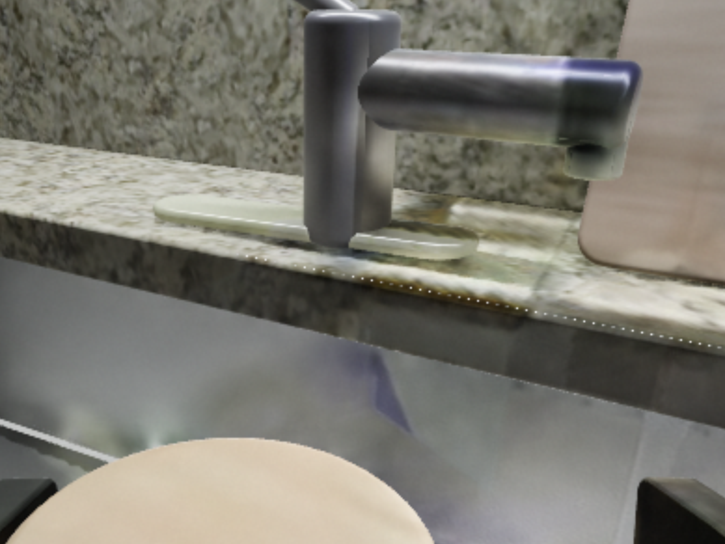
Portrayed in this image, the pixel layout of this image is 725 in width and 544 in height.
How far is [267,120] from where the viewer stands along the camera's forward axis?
0.55 metres

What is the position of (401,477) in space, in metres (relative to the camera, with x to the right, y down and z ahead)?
(0.020, 0.109, 0.380)

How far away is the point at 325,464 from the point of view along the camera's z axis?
8.8 cm

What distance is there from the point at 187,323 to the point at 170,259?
4.7 cm

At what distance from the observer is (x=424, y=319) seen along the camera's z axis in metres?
0.33

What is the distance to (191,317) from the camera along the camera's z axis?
41.4 cm

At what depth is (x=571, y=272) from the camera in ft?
1.17

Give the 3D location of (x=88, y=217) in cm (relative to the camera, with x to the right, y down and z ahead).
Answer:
(-16.2, -3.2, 42.3)

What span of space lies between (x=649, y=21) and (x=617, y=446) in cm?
19.5

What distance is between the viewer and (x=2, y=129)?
2.202 feet

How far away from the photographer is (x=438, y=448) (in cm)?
36.5

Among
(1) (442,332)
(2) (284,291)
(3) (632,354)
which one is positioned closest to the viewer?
(3) (632,354)

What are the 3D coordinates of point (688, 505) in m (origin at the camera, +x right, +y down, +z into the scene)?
(0.037, 0.027, 0.085)

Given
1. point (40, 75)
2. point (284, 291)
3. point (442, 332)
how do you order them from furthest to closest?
point (40, 75), point (284, 291), point (442, 332)

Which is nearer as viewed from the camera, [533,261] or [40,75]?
[533,261]

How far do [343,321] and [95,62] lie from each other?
0.38 metres

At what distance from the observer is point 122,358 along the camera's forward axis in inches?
17.71

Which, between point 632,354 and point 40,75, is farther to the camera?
point 40,75

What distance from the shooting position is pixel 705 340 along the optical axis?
0.29 meters

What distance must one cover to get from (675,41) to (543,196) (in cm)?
13.6

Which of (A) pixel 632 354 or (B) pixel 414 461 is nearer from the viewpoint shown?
(A) pixel 632 354

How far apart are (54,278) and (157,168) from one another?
0.457 feet

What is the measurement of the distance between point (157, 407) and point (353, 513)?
395 mm
